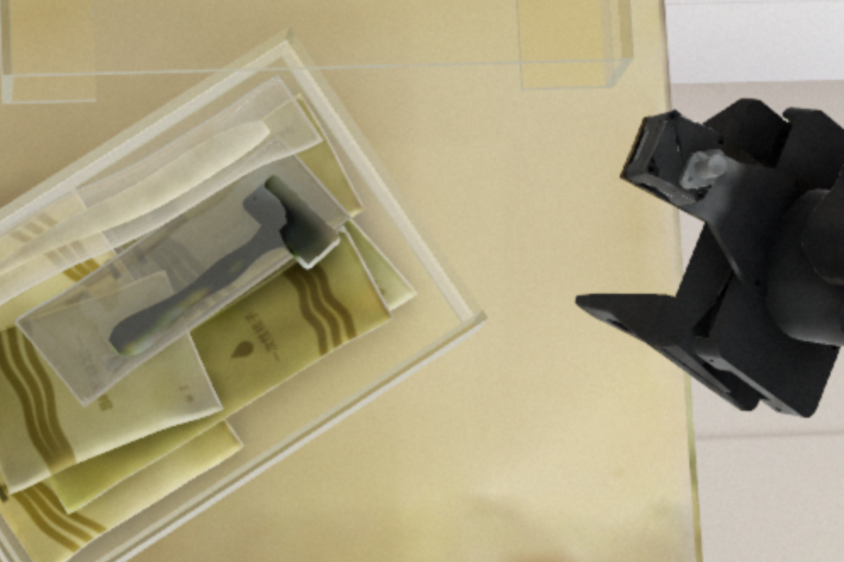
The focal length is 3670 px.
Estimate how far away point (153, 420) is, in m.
1.552
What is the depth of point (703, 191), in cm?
130.8
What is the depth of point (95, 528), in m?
1.571
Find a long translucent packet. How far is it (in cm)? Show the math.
Position in the image: (157, 189)
Opposite edges: (81, 186), (113, 247)
Apparent span = √((113 - 81)² + (247 - 186)²) = 69 px
Physical span ≈ 2.9 cm
Depth = focal length · physical span / apparent span = 3670 · 2.9 / 69 = 154.2 cm
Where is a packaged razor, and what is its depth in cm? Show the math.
Position in the image: (291, 214)
Opposite edges: (47, 362), (327, 190)
Apparent span = √((327 - 47)² + (362 - 190)²) = 329 px
Physical span ≈ 14.3 cm
Depth = focal length · physical span / apparent span = 3670 · 14.3 / 329 = 159.5 cm
